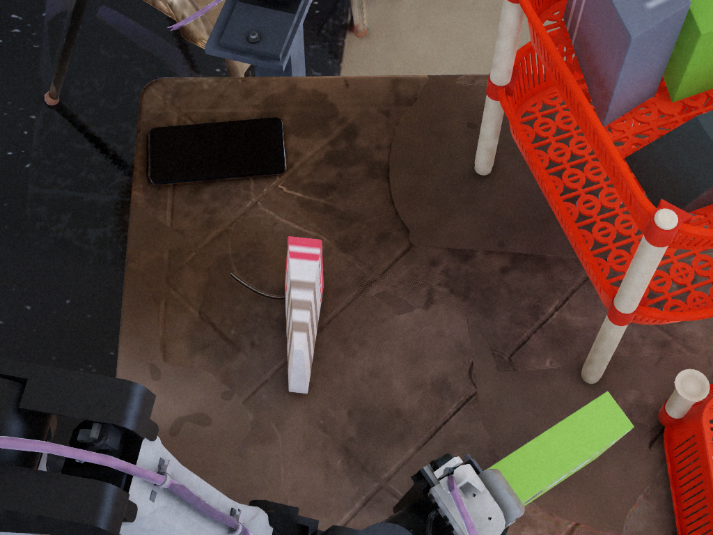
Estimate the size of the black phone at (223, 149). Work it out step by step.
Real size ≈ 14.9 cm
Edge pixels: (149, 156), (283, 145)
Size in pixels = √((283 - 149)² + (156 - 145)²) = 134 px
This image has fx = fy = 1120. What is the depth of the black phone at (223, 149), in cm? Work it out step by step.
Distance = focal length · real size / size in pixels = 1120 · 14.9 / 134 = 124.5 cm
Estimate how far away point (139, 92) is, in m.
2.101
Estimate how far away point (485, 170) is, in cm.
123.0
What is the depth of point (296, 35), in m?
1.331
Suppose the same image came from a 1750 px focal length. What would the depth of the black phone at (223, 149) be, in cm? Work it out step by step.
Distance = focal length · real size / size in pixels = 1750 · 14.9 / 134 = 194.6 cm
